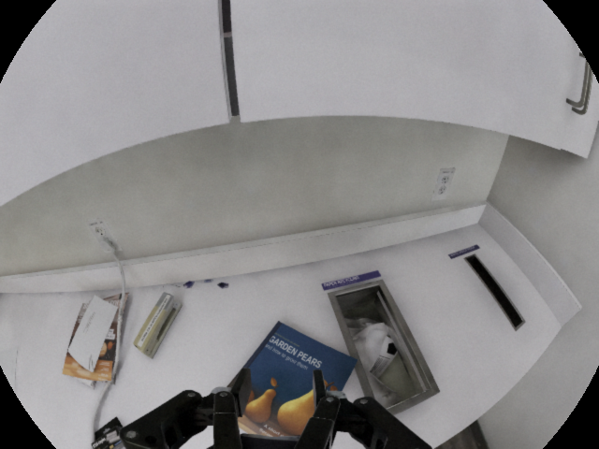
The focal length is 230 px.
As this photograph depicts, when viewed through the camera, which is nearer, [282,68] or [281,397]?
[282,68]

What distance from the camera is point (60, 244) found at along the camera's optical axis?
16.87 inches

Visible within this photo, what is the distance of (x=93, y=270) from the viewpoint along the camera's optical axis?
1.626ft

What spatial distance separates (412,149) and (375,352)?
567 millimetres

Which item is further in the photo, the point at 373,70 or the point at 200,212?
the point at 200,212

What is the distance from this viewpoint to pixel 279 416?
307mm

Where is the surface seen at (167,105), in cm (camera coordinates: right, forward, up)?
(-6.7, 9.1, 6.0)

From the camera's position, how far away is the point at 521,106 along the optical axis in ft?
0.40

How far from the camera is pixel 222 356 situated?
0.44 m

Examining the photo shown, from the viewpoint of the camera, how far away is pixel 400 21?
82 mm

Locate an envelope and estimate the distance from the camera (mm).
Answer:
(87,346), 365 mm

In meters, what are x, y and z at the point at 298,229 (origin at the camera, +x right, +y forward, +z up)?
(-0.004, 0.601, -0.014)

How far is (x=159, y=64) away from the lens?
76 mm

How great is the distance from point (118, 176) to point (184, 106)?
45.8cm

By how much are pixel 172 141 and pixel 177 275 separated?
1.248ft

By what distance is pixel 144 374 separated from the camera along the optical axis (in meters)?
0.37

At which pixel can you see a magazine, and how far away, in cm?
[104, 367], 34.0 cm

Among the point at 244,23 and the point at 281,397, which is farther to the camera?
the point at 281,397

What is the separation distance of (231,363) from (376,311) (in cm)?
61.5
